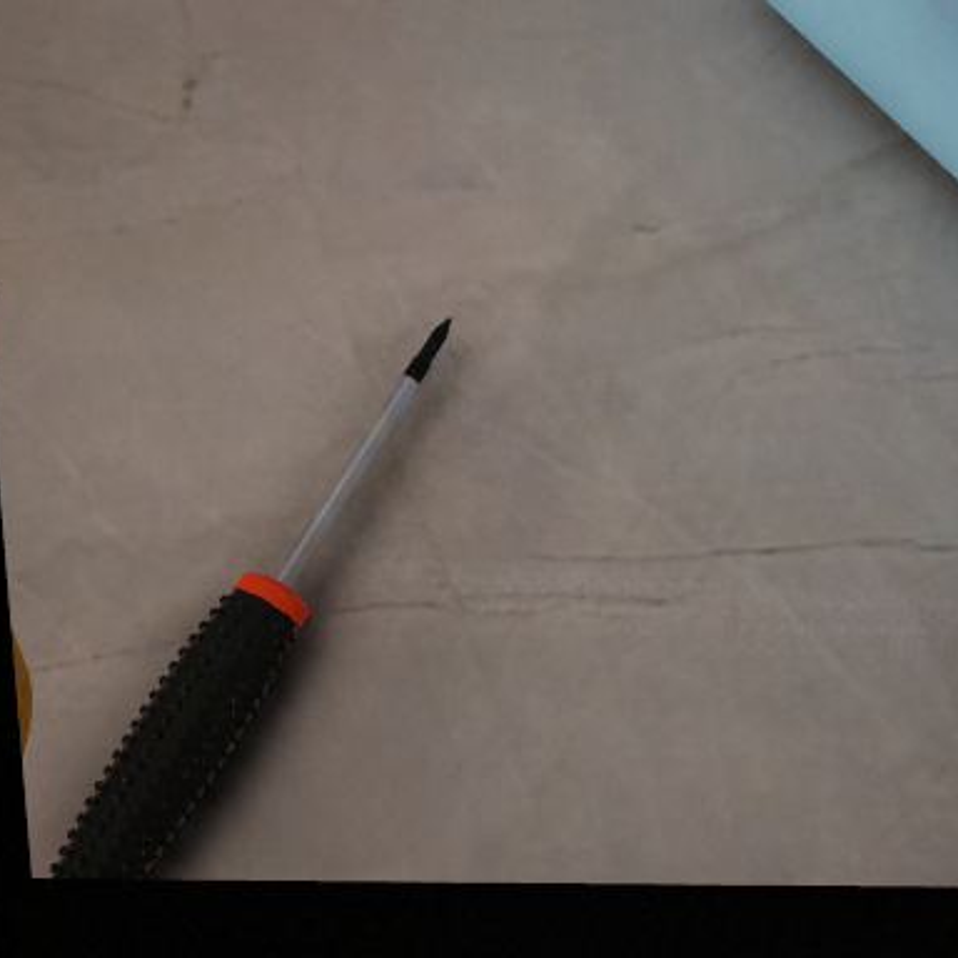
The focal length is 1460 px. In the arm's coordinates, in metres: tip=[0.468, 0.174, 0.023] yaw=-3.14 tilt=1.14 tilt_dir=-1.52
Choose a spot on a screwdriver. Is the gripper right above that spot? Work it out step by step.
Screwdriver: at (258, 614)
Going straight down, the gripper lands at: (697, 861)
Offset right in the image ≈ -0.058 m
Offset up in the image ≈ 0.032 m
Image right, in the arm's axes = (cos(yaw), sin(yaw)) = (cos(-3.14), sin(-3.14)) = (-1.000, -0.002)
Image up, in the arm's axes = (-sin(yaw), cos(yaw)) = (0.002, -1.000)
Move = offset right * image right + offset up * image up = -0.058 * (-1.000, -0.002) + 0.032 * (0.002, -1.000) = (0.058, -0.032) m
New position = tip + move = (0.468, 0.174) + (0.058, -0.032) = (0.526, 0.142) m
Length of the move = sqrt(0.058^2 + (-0.032)^2) = 0.066 m
Lined up (within 0.02 m)? 0.066 >= 0.02, so no
